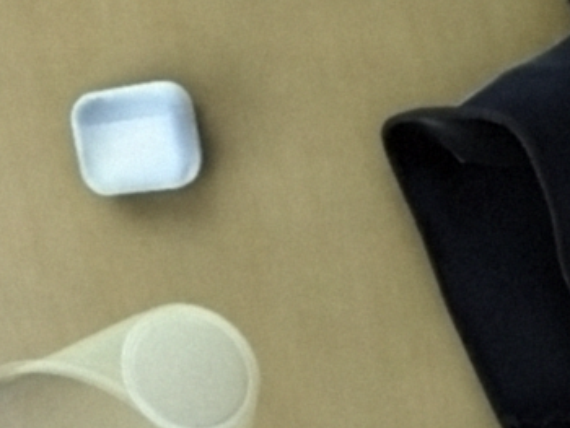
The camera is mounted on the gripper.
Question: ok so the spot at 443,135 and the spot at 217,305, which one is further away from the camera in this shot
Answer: spot at 217,305

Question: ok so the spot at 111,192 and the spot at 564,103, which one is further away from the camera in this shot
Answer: spot at 111,192

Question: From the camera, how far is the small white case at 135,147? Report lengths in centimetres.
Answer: 24.0

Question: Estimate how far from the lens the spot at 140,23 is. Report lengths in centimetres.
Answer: 25.4

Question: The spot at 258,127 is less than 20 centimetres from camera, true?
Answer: no

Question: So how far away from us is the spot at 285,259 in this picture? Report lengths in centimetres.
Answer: 25.9

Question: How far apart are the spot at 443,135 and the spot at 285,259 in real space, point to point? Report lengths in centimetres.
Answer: 8.3

